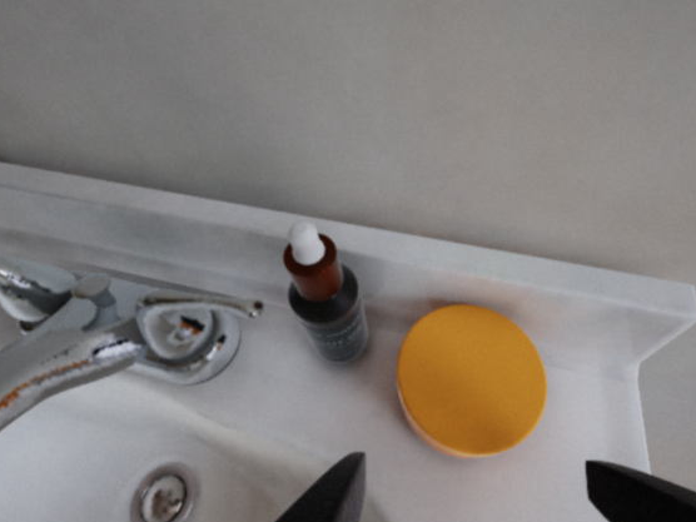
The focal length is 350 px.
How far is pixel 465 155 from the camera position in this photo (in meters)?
0.148

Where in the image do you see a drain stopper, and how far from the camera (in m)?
(154, 506), 0.307 m

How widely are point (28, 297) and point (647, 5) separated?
1.030 ft

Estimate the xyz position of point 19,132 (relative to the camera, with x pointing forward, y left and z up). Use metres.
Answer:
(0.241, 0.201, 0.080)

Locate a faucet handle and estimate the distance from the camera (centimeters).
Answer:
[10,276], 21.8 centimeters

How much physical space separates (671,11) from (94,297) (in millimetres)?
278

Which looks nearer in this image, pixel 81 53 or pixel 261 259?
pixel 81 53

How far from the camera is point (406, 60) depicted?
124mm

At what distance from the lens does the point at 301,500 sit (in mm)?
96

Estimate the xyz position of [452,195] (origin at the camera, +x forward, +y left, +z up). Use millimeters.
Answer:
(169, -54, 33)

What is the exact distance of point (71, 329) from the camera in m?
0.205

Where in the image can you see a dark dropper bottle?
[346, 334]

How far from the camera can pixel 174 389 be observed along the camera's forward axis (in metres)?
0.227

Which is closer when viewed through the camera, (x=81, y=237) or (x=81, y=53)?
(x=81, y=53)

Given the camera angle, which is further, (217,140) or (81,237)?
(81,237)

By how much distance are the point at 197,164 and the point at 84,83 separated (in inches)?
2.31

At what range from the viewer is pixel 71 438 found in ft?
1.100

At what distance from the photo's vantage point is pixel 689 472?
470 millimetres

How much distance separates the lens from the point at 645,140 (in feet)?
0.381

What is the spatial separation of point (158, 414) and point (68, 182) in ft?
0.638
